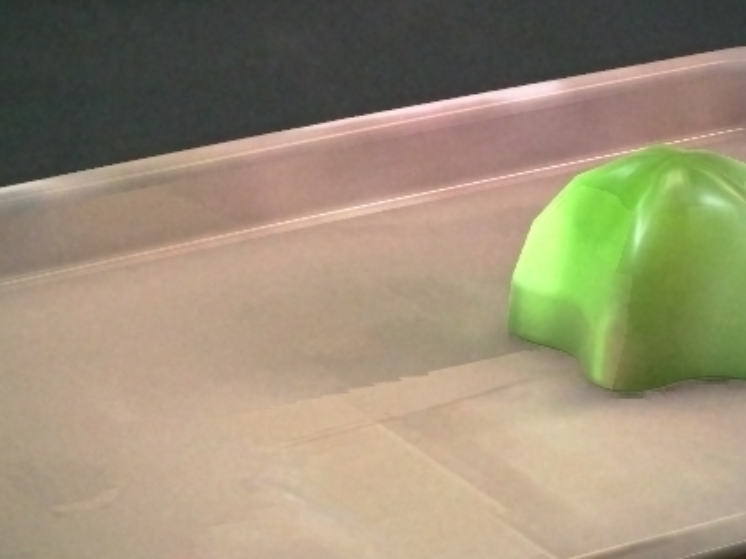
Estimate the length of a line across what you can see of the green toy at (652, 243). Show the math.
Physical span: about 3.3 cm
Edges: (649, 146), (658, 387)
Span in pixels = sqrt((658 - 649)^2 + (387 - 146)^2) = 241 px
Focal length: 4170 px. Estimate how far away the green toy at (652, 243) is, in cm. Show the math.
Distance from the camera = focal length * physical span / span in pixels = 4170 * 3.3 / 241 = 57.1 cm
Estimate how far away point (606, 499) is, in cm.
51.1
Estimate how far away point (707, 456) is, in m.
0.52
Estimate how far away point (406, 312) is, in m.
0.57
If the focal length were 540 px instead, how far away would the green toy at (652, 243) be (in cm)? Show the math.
Distance from the camera = focal length * physical span / span in pixels = 540 * 3.3 / 241 = 7.4 cm
